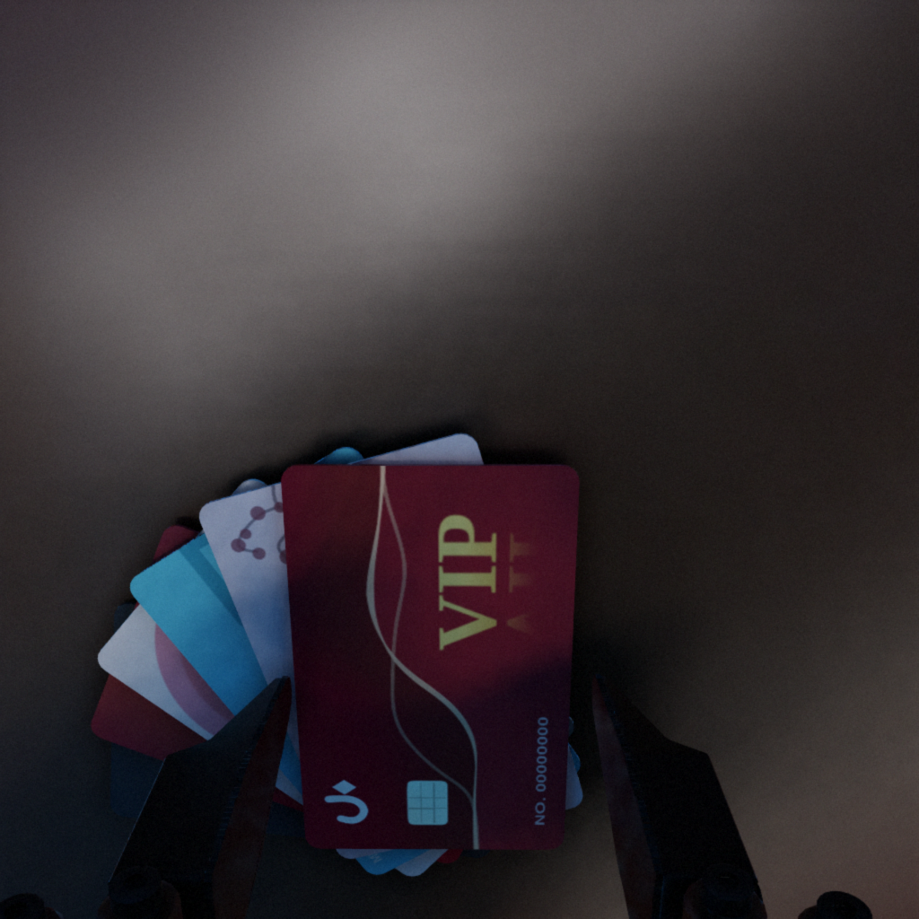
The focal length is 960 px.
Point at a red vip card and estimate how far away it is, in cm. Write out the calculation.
Pixel: (427, 659)
Endpoints: (292, 656), (571, 656)
Apparent span = 571 - 292 = 279 px
Real span: about 5.4 cm
Depth = focal length * real span / apparent span = 960 * 5.4 / 279 = 18.6 cm
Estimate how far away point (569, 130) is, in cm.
16.8
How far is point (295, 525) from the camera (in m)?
0.177
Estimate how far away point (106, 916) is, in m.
0.117
